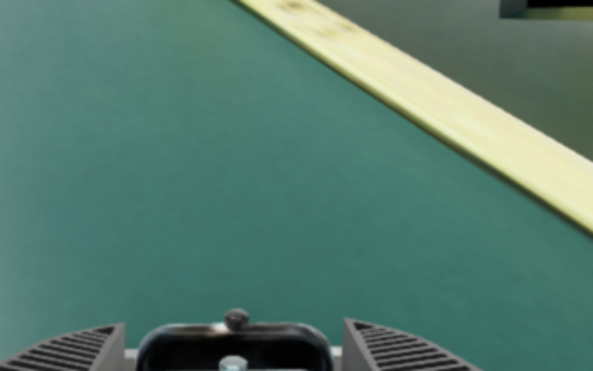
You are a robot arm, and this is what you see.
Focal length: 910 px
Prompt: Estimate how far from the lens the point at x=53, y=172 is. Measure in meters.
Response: ~0.339 m.

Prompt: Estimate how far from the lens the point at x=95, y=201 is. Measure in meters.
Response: ~0.324 m.

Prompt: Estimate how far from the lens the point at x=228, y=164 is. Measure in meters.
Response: ~0.349 m.

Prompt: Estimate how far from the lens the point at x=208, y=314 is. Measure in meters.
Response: ~0.276 m.

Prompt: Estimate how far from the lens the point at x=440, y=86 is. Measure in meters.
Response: ~0.401 m.

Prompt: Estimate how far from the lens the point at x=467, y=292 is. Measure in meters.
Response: ~0.290 m.

